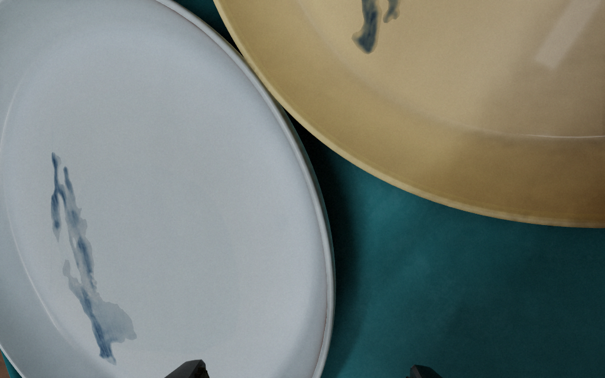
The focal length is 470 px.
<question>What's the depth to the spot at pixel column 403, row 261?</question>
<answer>14.6 cm</answer>
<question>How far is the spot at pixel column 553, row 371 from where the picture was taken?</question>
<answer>13.4 cm</answer>
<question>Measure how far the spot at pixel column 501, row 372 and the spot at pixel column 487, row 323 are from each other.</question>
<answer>1.6 cm</answer>
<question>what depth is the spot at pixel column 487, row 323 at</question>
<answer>13.9 cm</answer>
